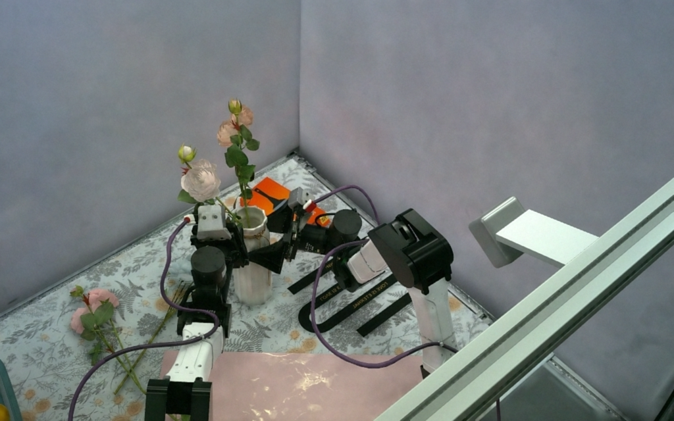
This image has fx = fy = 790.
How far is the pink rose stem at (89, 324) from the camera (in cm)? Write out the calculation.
Physical size ≈ 8.5 cm
Edges: (71, 326), (113, 322)
Size in pixels = sqrt((113 - 71)^2 + (326 - 322)^2) = 42 px
Distance = focal length * physical size / size in pixels = 790 * 8.5 / 42 = 159.9 cm
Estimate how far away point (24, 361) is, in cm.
160.7
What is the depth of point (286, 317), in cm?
170.5
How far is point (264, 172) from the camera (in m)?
2.034
